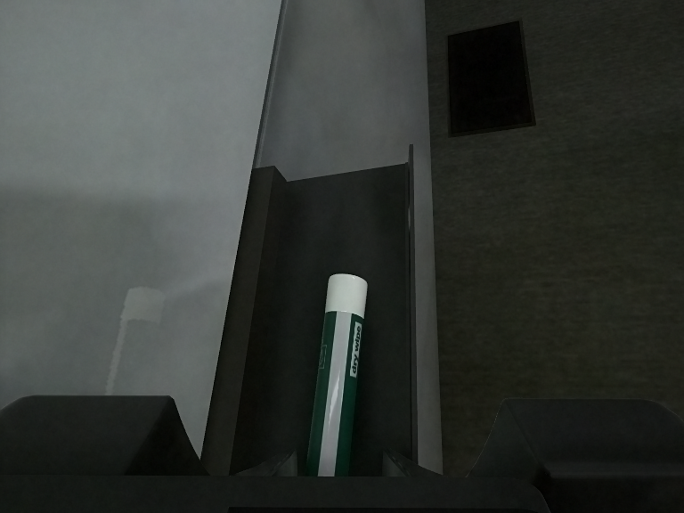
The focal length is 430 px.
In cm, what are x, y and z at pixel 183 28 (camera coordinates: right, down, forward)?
(-6.5, -9.3, 17.5)

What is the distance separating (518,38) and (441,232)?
73.5 cm

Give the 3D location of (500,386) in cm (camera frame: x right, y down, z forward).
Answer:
(36.0, 29.5, 97.3)

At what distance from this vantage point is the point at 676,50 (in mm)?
1196

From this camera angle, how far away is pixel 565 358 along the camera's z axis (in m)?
0.956

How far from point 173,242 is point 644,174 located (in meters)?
1.251

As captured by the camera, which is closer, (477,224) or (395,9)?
(395,9)

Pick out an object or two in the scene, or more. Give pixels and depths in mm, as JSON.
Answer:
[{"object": "green marker", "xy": [345, 319], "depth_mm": 169}]

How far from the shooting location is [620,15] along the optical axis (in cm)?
130.4

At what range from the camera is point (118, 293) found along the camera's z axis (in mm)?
132

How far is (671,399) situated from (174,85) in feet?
3.529

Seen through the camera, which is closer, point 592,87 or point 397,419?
point 397,419

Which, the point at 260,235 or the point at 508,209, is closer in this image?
the point at 260,235

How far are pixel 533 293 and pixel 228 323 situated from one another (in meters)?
0.994

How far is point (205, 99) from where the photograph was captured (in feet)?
0.607

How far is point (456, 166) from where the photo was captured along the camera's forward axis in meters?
1.255

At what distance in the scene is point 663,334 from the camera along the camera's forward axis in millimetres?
918

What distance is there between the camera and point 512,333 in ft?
3.321
